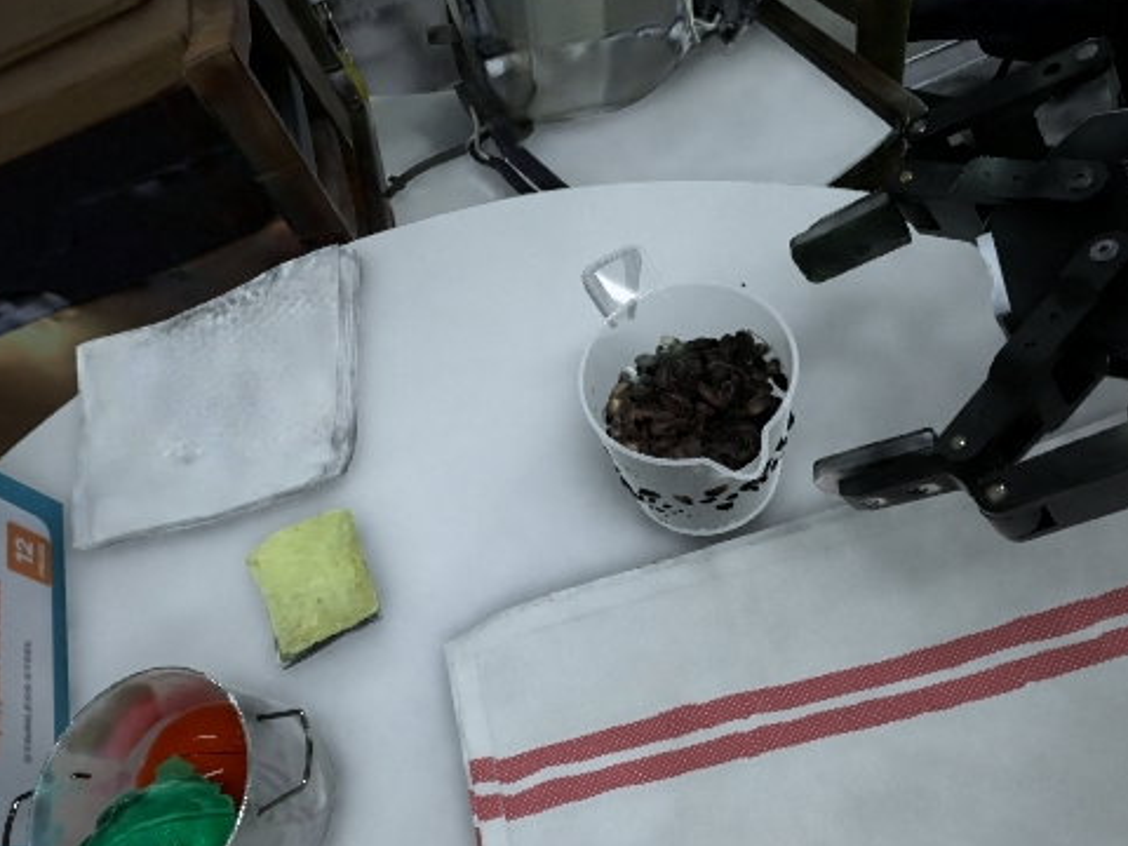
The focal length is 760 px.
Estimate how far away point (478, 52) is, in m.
0.714
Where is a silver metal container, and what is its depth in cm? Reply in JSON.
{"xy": [104, 760], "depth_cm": 32.0}
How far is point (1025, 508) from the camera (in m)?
0.194
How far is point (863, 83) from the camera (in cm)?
61.3
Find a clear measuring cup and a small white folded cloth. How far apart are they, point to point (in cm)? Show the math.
Clear measuring cup: at (685, 318), depth ≈ 31.8 cm
Small white folded cloth: at (170, 417), depth ≈ 43.4 cm
Difference in the image plane ≈ 27.9 cm
Depth difference = 43.4 − 31.8 = 11.6 cm
Distance = √(difference in the image plane² + depth difference²) = √(27.9² + 11.6²) = 30.2 cm
